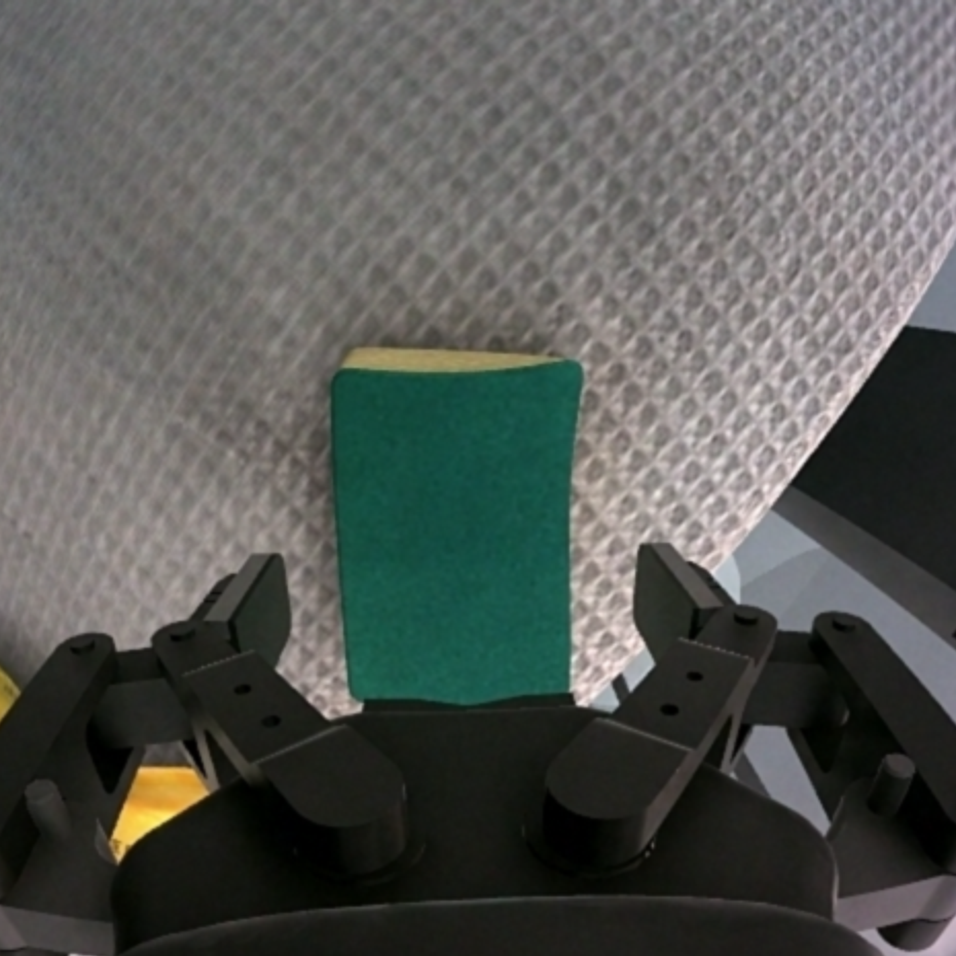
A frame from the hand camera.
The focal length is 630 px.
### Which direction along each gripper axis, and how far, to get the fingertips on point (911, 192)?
15.2 centimetres right, 11.6 centimetres up, 3.5 centimetres forward

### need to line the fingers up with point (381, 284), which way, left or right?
left

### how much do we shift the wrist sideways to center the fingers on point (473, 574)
0.3 centimetres right

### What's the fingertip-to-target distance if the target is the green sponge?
0.8 centimetres

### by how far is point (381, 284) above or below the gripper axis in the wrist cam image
7.1 centimetres up

